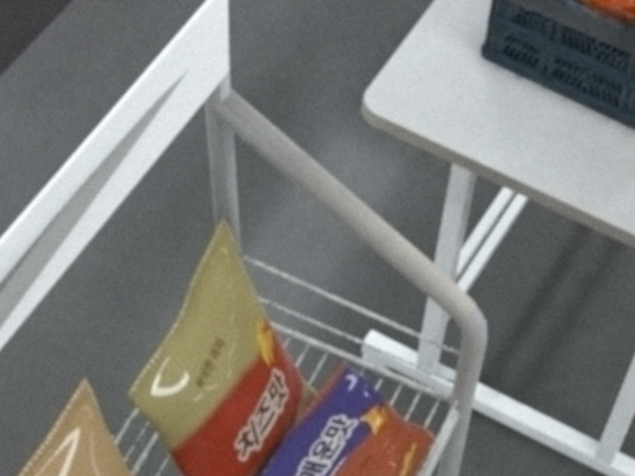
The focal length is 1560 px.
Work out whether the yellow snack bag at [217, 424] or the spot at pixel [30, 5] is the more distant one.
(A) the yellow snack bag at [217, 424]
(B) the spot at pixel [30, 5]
B
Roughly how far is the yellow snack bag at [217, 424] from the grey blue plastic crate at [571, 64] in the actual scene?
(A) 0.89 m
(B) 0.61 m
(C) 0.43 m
A
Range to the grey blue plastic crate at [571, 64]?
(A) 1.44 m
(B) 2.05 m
B
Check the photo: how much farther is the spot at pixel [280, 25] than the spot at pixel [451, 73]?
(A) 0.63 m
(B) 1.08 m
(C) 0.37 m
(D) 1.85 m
B
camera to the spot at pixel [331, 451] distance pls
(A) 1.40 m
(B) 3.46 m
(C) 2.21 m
A
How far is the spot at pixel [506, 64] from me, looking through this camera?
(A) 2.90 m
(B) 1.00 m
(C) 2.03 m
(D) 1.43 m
C
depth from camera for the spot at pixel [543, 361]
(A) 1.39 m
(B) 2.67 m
B
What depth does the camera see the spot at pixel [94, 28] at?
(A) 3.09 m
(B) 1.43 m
A
